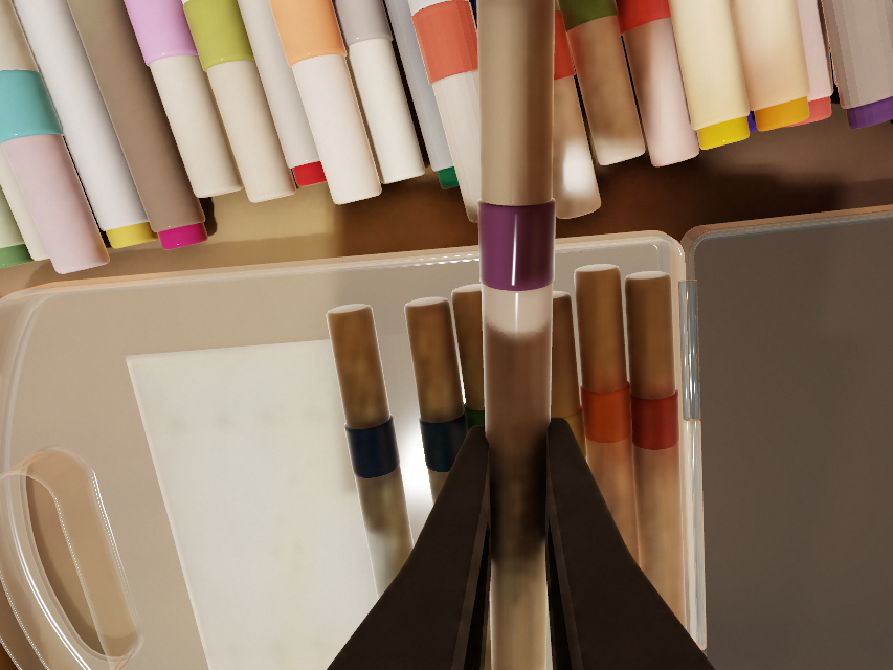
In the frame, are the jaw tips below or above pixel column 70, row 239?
Below.

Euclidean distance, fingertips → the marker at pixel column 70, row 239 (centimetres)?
9.8 centimetres.

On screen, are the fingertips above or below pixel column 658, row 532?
Above.

